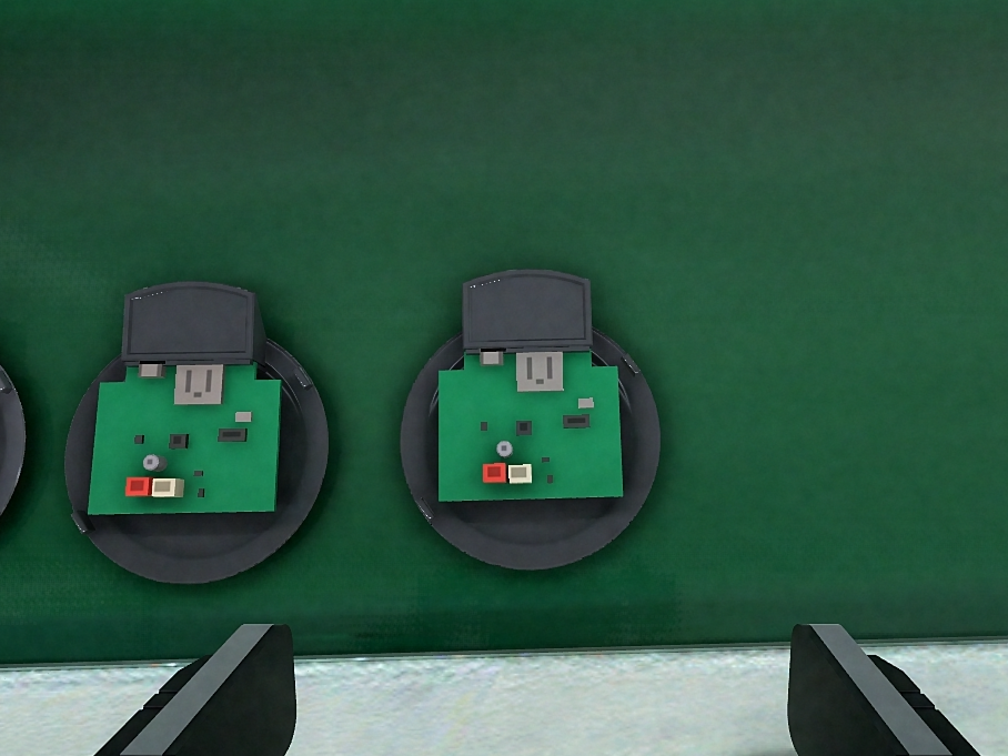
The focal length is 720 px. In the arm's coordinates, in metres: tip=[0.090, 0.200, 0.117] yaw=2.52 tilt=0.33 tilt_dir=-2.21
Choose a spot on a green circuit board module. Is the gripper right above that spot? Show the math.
Green circuit board module: pixel (188, 406)
Where the gripper would land: (546, 597)
Offset right in the image ≈ -0.120 m
Offset up in the image ≈ 0.063 m
Image right, in the arm's axes = (cos(yaw), sin(yaw)) = (cos(2.52), sin(2.52)) = (-0.813, 0.582)
Image up, in the arm's axes = (-sin(yaw), cos(yaw)) = (-0.582, -0.813)
Move = offset right * image right + offset up * image up = -0.120 * (-0.813, 0.582) + 0.063 * (-0.582, -0.813) = (0.061, -0.121) m
Goal = tip + move = (0.090, 0.200) + (0.061, -0.121) = (0.151, 0.079) m
Length of the move = sqrt(0.061^2 + (-0.121)^2) = 0.136 m
Lined up (within 0.02 m)? 0.136 >= 0.02, so no
